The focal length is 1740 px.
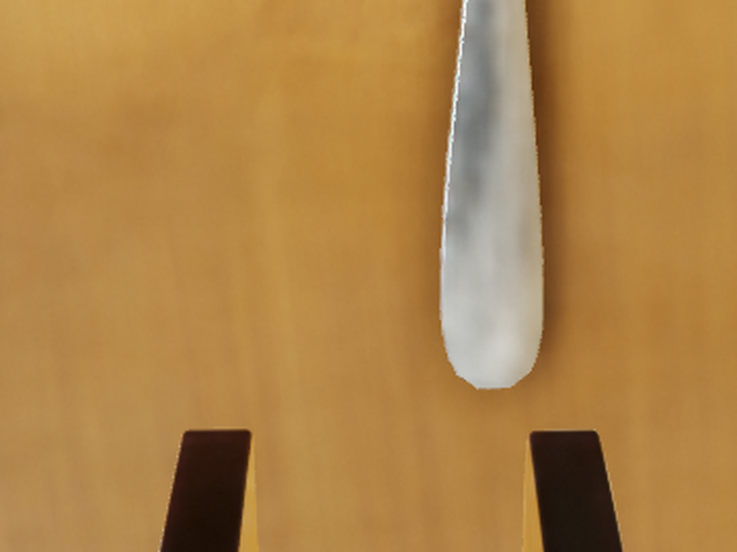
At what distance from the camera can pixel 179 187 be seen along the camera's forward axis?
25.8cm

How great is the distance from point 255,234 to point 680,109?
0.214ft

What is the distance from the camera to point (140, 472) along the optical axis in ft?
0.881

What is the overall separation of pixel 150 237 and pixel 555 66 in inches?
2.55

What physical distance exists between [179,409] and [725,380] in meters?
0.083

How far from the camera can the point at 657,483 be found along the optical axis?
0.879 ft

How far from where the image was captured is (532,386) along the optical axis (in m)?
0.265

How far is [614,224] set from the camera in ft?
0.848

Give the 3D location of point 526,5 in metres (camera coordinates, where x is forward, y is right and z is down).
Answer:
(0.251, 0.023, -0.039)

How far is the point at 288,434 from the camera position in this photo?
267 mm

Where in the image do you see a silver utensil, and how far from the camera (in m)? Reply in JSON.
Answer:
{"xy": [489, 202], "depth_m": 0.253}

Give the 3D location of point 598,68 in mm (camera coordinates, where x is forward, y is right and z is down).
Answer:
(253, 33, -30)

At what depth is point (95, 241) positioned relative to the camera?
10.24 inches

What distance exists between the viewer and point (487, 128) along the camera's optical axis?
25.0 cm
